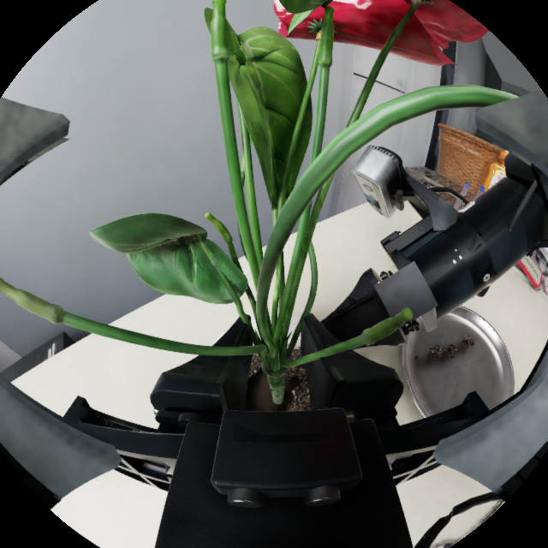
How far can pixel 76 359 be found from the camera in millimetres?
227

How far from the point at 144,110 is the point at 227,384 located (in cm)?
56.0

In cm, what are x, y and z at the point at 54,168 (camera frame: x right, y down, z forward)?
(-48.7, -23.4, 28.4)

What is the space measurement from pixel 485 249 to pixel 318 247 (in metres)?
0.306

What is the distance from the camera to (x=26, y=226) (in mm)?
293

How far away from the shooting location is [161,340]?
0.169ft

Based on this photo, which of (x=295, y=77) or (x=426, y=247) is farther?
(x=426, y=247)

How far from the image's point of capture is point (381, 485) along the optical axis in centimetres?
2.2

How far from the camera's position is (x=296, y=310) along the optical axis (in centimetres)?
29.5

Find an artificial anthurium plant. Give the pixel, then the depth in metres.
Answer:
[279, 135], 0.092 metres

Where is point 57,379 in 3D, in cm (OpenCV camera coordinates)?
(-32.6, 15.9, 19.7)

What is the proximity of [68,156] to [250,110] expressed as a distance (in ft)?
1.772

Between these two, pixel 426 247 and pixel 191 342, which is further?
pixel 191 342

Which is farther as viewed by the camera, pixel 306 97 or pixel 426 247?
pixel 426 247

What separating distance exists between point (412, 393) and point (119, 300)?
2.528ft

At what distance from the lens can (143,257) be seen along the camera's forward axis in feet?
0.369

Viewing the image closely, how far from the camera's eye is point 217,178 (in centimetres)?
57.5

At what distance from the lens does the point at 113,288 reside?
0.567m
